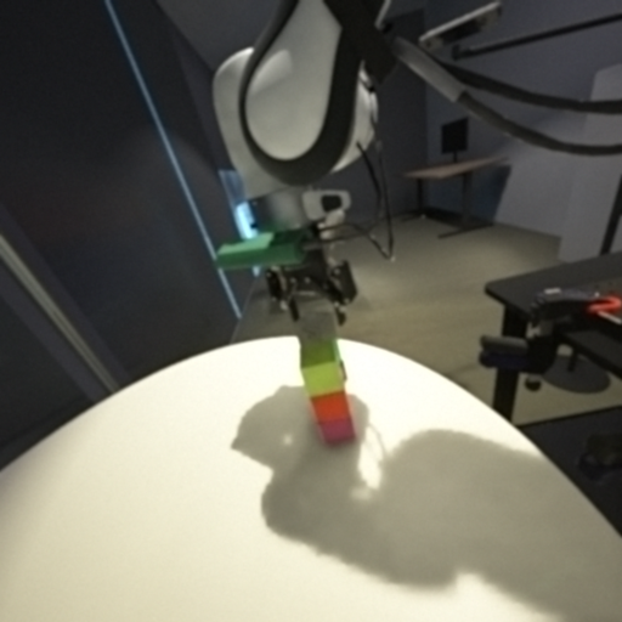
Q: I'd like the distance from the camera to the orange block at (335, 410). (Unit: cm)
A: 38.0 centimeters
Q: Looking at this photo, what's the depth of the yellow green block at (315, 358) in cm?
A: 35.4 centimeters
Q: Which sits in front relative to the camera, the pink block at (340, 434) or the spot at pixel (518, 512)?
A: The spot at pixel (518, 512)
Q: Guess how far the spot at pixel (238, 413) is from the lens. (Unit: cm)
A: 51.7 centimeters
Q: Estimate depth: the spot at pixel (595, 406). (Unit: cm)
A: 107.2 centimeters
